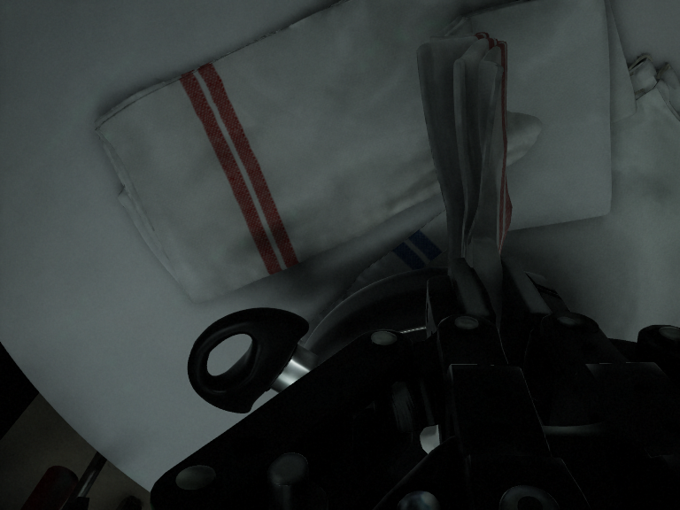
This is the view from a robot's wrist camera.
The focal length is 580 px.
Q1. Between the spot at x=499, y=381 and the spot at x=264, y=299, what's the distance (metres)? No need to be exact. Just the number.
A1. 0.37

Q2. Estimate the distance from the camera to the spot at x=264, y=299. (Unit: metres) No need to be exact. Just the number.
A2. 0.46

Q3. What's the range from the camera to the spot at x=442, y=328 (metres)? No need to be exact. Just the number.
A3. 0.12

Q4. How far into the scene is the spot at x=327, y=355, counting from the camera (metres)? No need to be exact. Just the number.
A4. 0.36

